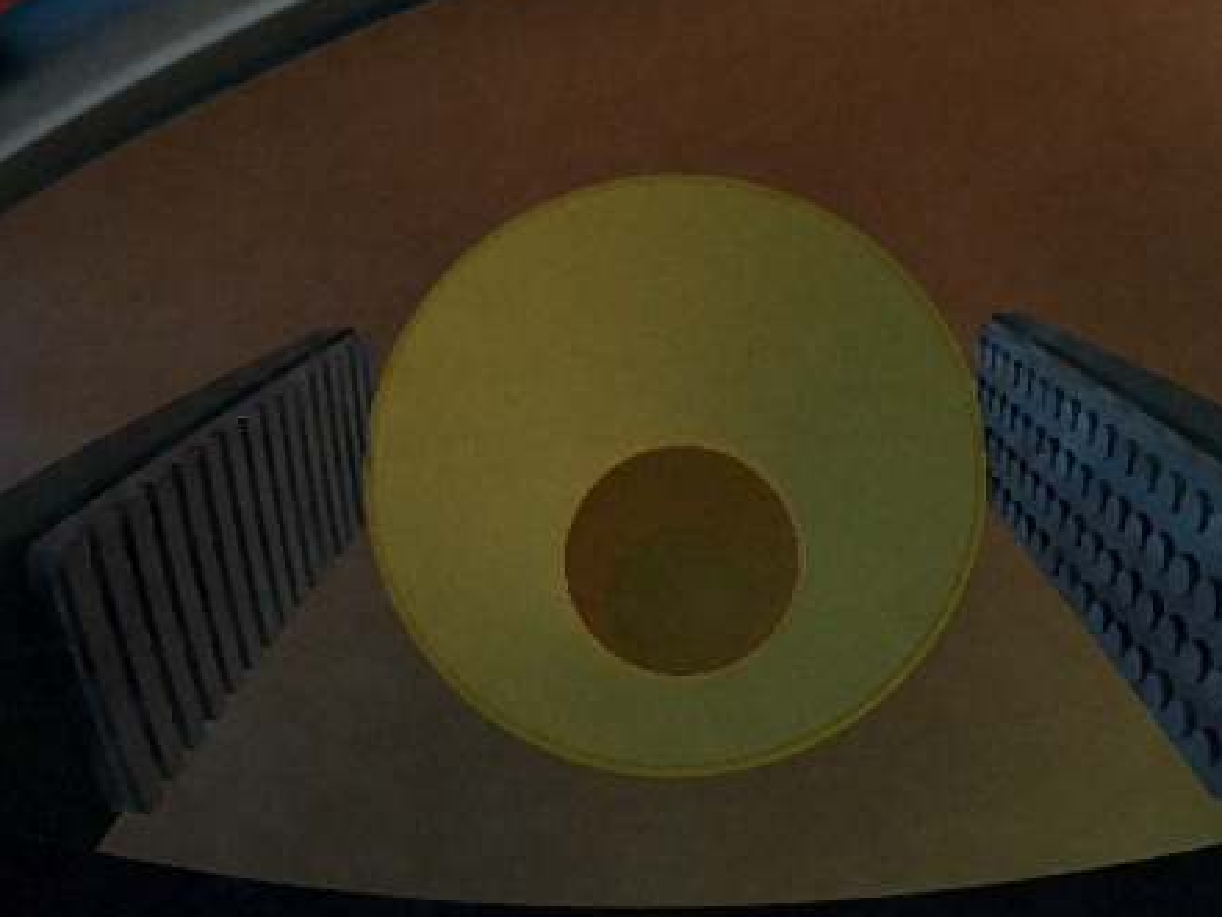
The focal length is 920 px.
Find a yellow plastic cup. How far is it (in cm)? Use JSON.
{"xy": [680, 480], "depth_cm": 19.1}
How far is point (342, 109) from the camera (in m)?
0.37
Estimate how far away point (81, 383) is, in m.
0.33
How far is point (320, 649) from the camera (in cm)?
30.3
